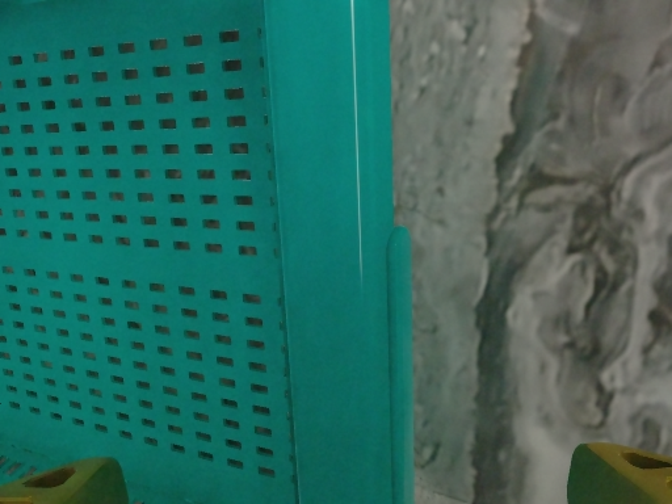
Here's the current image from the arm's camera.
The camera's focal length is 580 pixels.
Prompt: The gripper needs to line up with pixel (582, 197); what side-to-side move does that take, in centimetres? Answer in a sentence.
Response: I'd say 6.7 cm right.

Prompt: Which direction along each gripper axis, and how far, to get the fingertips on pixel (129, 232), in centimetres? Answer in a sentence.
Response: You'd move 8.2 cm left, 1.3 cm down and 14.0 cm forward.

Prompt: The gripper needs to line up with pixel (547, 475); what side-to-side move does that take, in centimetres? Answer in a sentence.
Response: I'd say 6.6 cm right.

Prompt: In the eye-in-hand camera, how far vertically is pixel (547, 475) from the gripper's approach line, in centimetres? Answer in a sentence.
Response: Offset is 6.6 cm down.

